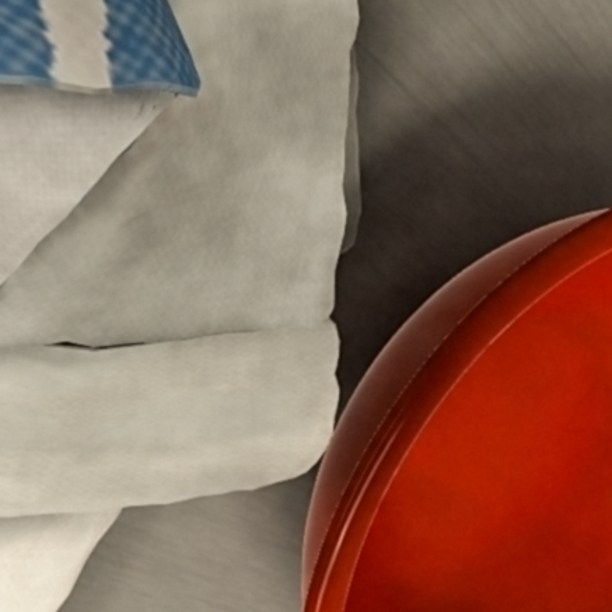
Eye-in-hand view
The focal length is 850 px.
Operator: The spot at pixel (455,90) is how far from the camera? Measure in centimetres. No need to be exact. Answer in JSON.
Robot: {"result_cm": 19}
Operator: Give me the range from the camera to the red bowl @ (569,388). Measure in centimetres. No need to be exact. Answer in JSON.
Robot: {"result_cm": 22}
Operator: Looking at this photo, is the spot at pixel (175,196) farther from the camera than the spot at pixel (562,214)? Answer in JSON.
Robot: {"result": false}
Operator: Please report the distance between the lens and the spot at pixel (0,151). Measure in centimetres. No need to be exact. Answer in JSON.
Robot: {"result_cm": 9}
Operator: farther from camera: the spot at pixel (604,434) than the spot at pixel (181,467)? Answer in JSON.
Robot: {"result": true}
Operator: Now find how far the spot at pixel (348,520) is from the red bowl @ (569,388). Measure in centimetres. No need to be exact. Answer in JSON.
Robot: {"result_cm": 11}
